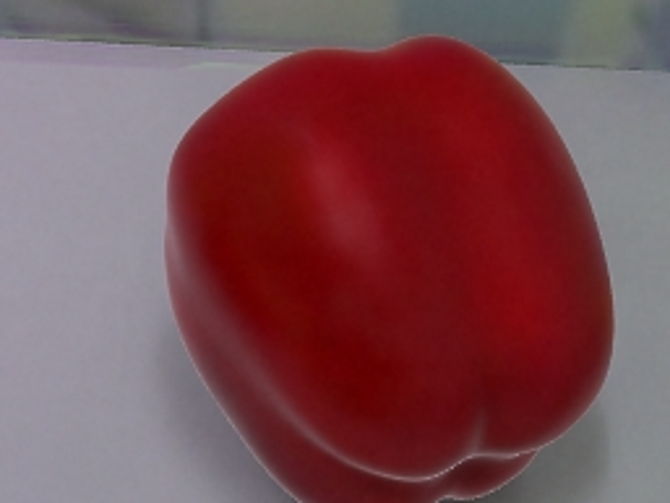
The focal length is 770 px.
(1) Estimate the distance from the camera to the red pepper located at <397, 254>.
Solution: Close to 11.5 cm.
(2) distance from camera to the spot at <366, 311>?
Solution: The camera is 11.3 cm from the spot at <366, 311>.
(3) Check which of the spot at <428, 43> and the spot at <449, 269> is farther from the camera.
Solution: The spot at <428, 43> is the more distant one.
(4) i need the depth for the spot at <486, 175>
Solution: About 12.4 cm from the camera.
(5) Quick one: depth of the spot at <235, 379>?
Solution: About 13.2 cm.
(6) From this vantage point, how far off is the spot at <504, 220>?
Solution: About 12.2 cm.
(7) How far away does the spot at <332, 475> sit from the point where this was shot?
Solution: The depth is 12.7 cm.
